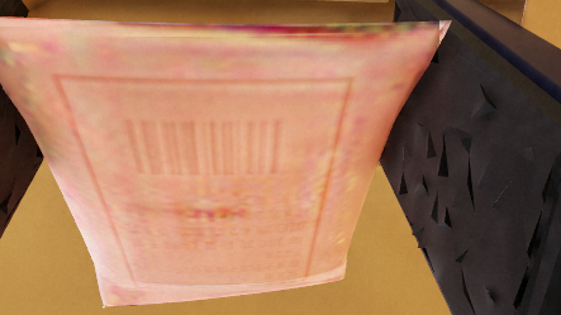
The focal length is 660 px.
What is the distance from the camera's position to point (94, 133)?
7.8 cm

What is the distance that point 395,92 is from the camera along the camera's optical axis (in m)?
0.08

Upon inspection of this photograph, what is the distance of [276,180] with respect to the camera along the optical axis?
86mm

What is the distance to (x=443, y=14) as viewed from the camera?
0.07m

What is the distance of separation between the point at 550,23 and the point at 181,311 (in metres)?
0.15

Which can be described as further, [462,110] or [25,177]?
[25,177]

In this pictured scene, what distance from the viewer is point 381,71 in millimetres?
72

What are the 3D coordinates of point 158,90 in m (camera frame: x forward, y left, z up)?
(0.073, 0.014, 0.008)

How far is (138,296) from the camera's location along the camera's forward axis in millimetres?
128

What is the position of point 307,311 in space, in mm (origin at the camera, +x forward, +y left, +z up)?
(214, -9, -51)

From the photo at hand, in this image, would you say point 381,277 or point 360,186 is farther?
point 381,277

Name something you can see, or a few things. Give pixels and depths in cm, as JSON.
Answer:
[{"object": "flat pink packet", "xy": [229, 210], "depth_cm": 9.2}]

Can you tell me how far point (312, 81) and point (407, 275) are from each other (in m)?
0.16

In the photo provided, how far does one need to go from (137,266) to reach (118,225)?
0.59 inches

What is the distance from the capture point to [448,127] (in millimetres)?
66

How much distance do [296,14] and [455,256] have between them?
0.38 metres

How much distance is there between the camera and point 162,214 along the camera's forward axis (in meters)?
0.09
